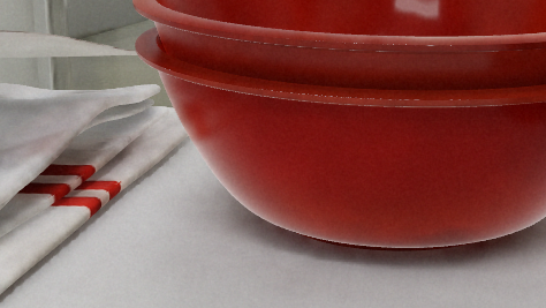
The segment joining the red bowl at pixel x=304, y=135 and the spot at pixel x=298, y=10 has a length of 0.131 m.
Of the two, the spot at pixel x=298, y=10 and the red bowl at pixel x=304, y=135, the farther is the spot at pixel x=298, y=10.
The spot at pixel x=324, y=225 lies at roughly 0.282 m from the camera.
